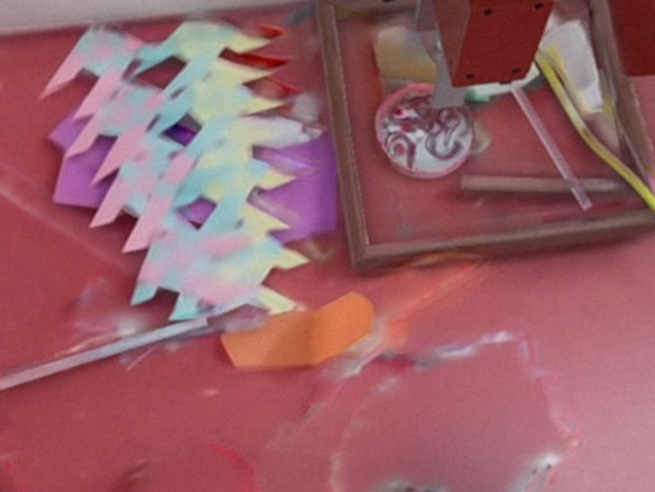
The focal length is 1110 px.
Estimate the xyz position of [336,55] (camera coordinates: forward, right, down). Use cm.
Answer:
(83.1, 0.7, -14.2)

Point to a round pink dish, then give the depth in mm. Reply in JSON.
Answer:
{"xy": [409, 130], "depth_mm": 827}

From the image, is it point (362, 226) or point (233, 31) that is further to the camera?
point (233, 31)

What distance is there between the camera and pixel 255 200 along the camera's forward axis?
2.638ft

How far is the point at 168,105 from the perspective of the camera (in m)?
0.82

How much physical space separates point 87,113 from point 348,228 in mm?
214

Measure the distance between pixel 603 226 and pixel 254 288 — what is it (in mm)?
251

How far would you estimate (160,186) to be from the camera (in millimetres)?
797

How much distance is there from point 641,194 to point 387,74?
21.1 cm

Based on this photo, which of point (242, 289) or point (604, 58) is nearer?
point (242, 289)

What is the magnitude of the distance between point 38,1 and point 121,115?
0.347ft

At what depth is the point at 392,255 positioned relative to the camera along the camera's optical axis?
0.77 metres

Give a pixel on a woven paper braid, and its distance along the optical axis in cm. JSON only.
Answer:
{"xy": [148, 158], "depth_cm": 80.5}

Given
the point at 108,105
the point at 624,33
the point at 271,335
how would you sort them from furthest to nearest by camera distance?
the point at 108,105 → the point at 271,335 → the point at 624,33

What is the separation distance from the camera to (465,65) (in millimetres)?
591

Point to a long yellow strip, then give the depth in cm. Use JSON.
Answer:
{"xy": [562, 95], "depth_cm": 83.7}

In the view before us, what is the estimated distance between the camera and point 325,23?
2.764ft

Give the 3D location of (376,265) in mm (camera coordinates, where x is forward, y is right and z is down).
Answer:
(774, 34, 13)

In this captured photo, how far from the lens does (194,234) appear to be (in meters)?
0.79

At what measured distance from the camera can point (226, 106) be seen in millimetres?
824
